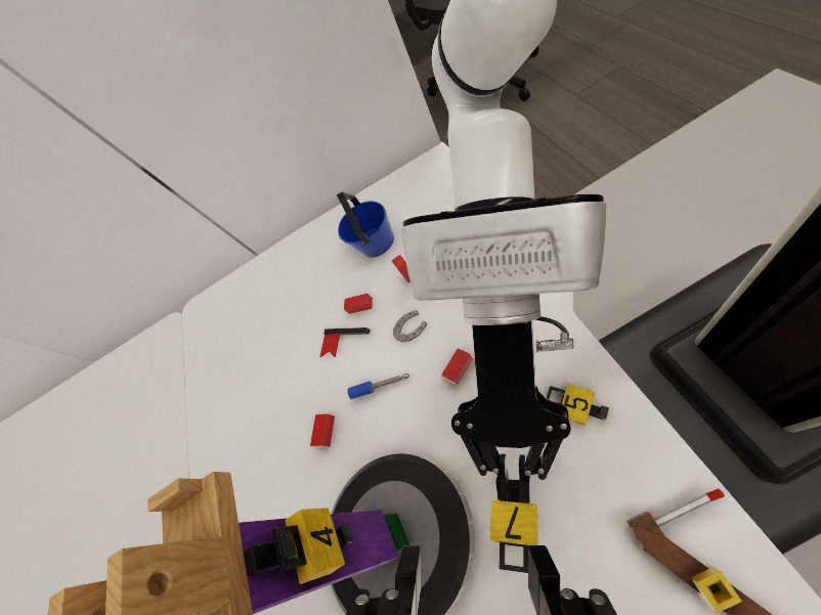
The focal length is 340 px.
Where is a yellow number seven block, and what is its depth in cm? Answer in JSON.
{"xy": [511, 518], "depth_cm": 26.8}
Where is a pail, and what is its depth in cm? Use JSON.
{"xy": [369, 231], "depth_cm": 58.4}
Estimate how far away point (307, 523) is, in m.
0.206
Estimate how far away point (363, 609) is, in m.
0.113
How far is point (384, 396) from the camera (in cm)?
44.8
